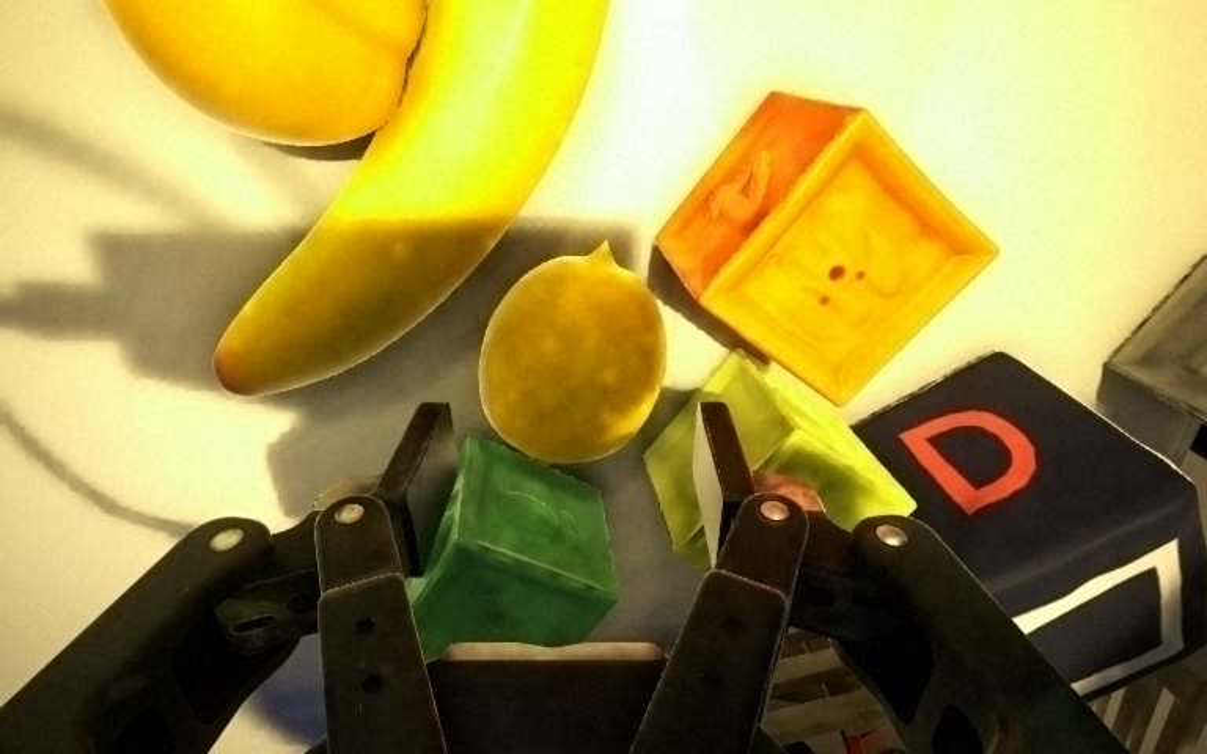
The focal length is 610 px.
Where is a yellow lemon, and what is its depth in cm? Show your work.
Location: (599, 319)
Edges: (496, 431), (650, 290)
Apparent size = √((650 − 496)² + (431 − 290)²) = 209 px
Real size ≈ 5.5 cm
Depth = focal length × real size ÷ apparent size = 610 × 5.5 ÷ 209 = 16.1 cm
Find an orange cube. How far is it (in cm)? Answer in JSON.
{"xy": [844, 275], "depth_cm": 14.6}
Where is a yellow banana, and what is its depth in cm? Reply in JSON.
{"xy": [513, 101], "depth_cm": 13.1}
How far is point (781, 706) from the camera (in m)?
0.286
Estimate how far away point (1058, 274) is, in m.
0.212
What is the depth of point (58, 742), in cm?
7.1
